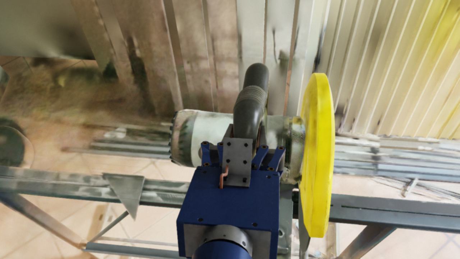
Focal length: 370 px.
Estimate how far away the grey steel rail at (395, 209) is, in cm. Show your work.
Actual size ≈ 7.0 cm
Opposite edges: (394, 228), (396, 199)
Size in the image = √((396 − 394)² + (228 − 199)²) = 29 px
Distance = focal length × actual size ÷ size in the image = 370 × 7.0 ÷ 29 = 89.3 cm
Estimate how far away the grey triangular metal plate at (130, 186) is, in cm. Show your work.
Actual size ≈ 7.3 cm
Opposite edges: (122, 193), (146, 177)
Size in the image = √((146 − 122)² + (193 − 177)²) = 29 px
Distance = focal length × actual size ÷ size in the image = 370 × 7.3 ÷ 29 = 93.1 cm
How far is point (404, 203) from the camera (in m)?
0.890
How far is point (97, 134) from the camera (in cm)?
214.0
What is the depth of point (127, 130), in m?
2.184
